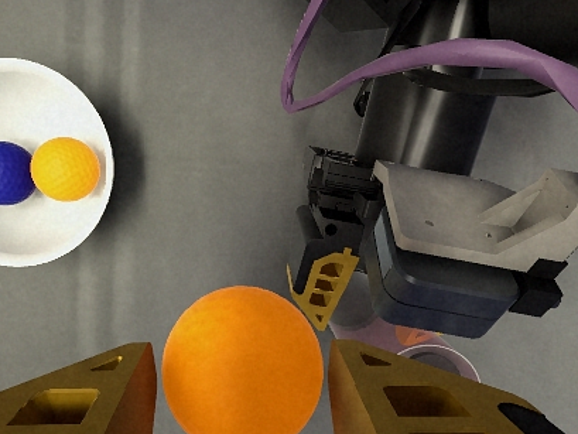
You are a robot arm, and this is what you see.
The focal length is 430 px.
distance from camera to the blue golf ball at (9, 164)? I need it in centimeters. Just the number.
22.9
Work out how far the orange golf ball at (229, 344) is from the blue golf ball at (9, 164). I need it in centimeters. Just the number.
21.2
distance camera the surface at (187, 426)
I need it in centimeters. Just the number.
8.9
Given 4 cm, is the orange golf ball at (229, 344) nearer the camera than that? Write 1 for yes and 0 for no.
0
